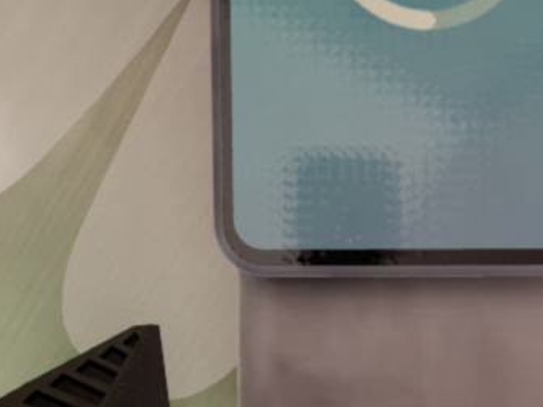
Operator: point [279, 42] or point [52, 215] nearer to camera
A) point [52, 215] B) point [279, 42]
Robot: B
Operator: what's the gap in depth from point [410, 306] to point [21, 319]
A) 5 cm B) 3 cm
Robot: A
Operator: Checking: how far is point [354, 95] from my camera right now?
A) 6 cm B) 11 cm
Robot: B
Operator: Any idea how far point [354, 95] is from point [407, 63] (cm)? No need to be exact.
Robot: 1 cm
